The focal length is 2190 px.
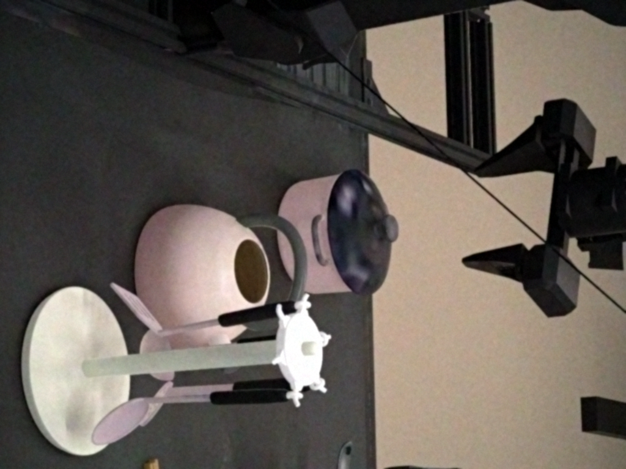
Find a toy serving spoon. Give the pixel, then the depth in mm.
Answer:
(132, 411), 1624 mm

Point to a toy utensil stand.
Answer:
[95, 361]

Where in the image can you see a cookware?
(354, 240)

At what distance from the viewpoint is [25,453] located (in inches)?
63.09

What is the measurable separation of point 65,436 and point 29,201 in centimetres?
17.8

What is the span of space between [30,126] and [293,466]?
1.460 ft

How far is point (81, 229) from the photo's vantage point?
1693 mm

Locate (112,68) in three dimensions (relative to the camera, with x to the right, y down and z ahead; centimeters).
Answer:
(-16.0, -13.3, 175.4)

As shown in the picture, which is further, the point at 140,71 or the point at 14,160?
the point at 140,71

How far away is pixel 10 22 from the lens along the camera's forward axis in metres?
1.64

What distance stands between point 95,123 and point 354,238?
301mm

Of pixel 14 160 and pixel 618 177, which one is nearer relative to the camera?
pixel 14 160

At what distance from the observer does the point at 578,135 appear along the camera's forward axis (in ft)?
6.15

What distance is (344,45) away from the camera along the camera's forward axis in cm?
178.0

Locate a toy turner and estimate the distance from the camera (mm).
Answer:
[256, 314], 1584 mm

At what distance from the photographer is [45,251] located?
165.0 cm

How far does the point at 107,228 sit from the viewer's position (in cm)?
172.4

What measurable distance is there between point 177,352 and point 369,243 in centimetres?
37.1

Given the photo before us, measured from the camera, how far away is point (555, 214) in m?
1.86

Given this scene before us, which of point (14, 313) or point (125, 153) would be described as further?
point (125, 153)

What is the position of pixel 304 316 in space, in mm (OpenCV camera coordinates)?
(-6, 59, 1564)
